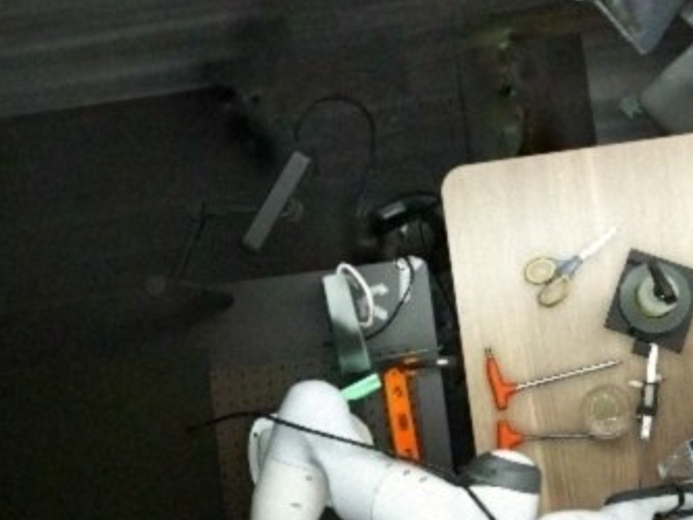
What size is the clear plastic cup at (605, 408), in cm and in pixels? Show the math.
Physical size: about 9.5 cm
Edges: (598, 385), (615, 436)
Size in the image = sqrt((615 - 598)^2 + (436 - 385)^2) = 54 px
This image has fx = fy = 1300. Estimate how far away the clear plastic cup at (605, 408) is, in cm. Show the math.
Distance from the camera = focal length * physical size / size in the image = 1300 * 9.5 / 54 = 228.7 cm
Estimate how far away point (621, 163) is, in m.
2.445
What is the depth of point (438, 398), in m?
2.381
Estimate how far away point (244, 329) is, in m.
2.421
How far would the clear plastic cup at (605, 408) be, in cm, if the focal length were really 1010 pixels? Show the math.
Distance from the camera = focal length * physical size / size in the image = 1010 * 9.5 / 54 = 177.7 cm
